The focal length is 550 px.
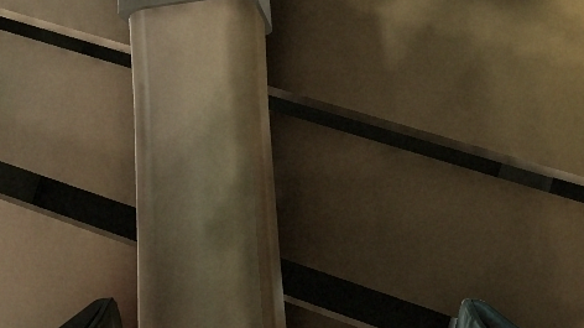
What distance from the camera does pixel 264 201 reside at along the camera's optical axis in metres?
0.116

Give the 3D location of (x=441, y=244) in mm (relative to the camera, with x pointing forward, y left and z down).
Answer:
(139, -38, 20)

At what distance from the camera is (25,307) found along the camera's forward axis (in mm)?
144

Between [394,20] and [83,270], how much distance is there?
102 mm

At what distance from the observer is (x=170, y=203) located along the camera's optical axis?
114 mm

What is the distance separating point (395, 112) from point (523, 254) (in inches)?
1.86

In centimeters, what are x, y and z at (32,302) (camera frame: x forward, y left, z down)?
(14.4, 6.9, 3.7)

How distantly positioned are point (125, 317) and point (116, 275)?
11mm

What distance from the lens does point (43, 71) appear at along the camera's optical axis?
0.161 metres

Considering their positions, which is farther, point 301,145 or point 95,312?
point 301,145

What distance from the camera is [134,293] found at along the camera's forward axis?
0.461 feet

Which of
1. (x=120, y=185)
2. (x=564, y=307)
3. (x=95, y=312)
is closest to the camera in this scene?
(x=95, y=312)

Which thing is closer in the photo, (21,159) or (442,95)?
(442,95)

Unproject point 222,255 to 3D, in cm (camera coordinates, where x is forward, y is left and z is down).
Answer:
(11.0, 1.4, 1.9)

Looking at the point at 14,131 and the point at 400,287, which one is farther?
the point at 14,131

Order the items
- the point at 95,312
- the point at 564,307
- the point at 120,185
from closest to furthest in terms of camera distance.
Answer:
the point at 95,312 → the point at 564,307 → the point at 120,185

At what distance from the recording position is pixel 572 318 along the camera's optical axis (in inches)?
5.23

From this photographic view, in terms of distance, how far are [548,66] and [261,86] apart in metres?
0.069

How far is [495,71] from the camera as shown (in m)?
0.136

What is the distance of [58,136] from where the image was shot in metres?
0.158

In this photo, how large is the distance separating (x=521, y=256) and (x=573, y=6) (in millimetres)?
61

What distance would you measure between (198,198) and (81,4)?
76 millimetres

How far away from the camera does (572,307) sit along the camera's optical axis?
0.133 meters
